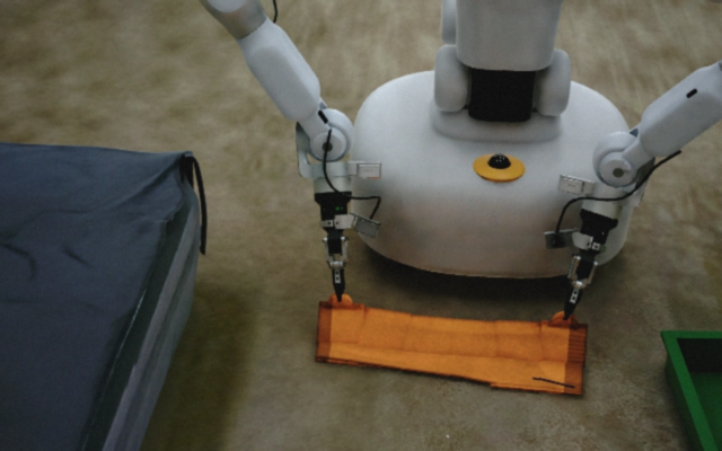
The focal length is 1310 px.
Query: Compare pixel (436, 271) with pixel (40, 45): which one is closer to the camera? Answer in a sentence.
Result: Pixel (436, 271) is in front.
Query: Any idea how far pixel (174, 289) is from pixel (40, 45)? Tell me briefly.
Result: About 5.1 ft.
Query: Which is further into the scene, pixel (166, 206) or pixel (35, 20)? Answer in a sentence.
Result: Pixel (35, 20) is more distant.
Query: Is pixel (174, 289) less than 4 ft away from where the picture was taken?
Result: no
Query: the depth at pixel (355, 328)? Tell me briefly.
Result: Looks like 7.8 ft.
